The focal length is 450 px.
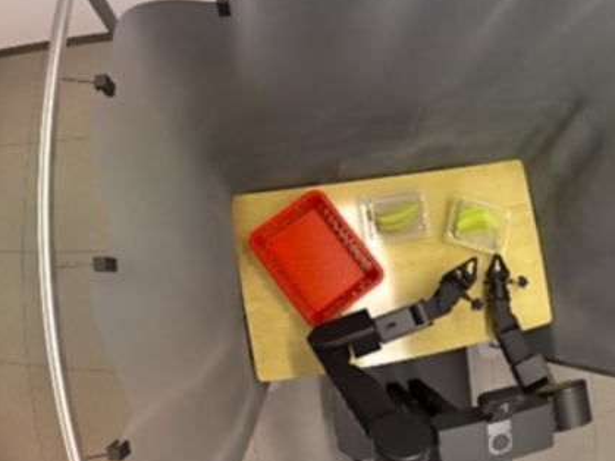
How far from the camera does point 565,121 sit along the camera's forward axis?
1.080 m

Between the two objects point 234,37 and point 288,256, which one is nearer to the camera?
point 234,37

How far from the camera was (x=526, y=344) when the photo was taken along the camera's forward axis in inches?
50.16

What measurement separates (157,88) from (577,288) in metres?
1.265

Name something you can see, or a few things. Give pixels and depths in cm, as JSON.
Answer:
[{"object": "red plastic basket", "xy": [328, 225], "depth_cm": 143.4}, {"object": "clear plastic clamshell container", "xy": [488, 229], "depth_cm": 133.5}]

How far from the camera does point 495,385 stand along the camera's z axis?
208.7 cm

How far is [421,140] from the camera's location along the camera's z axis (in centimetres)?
121.6

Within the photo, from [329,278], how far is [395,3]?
3.183 feet

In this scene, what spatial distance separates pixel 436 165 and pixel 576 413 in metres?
0.919

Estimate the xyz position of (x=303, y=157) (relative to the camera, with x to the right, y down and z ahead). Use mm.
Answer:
(-13, -194, 1205)

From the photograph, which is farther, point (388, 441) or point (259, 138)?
point (259, 138)

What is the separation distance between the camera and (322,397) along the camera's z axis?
208.4 centimetres

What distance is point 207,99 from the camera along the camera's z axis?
2.463 feet

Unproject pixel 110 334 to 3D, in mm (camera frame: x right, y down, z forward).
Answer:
(-205, 112, 438)

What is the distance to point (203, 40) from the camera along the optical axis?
560mm

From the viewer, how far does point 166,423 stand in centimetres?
56.6

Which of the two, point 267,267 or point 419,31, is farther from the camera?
point 267,267

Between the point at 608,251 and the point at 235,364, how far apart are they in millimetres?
1019
